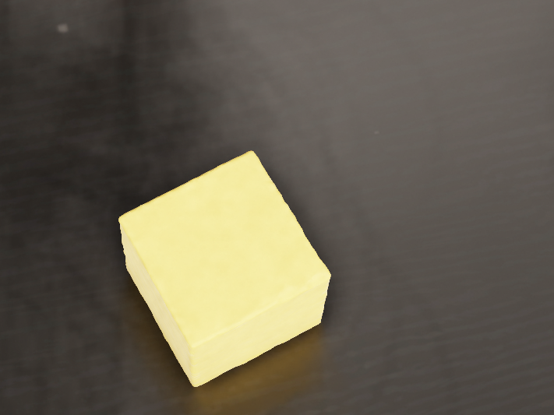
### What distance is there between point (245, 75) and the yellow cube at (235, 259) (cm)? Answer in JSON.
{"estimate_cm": 7.2}

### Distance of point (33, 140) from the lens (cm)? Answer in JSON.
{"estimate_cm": 40.2}

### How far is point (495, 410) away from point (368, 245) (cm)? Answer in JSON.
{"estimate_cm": 5.1}

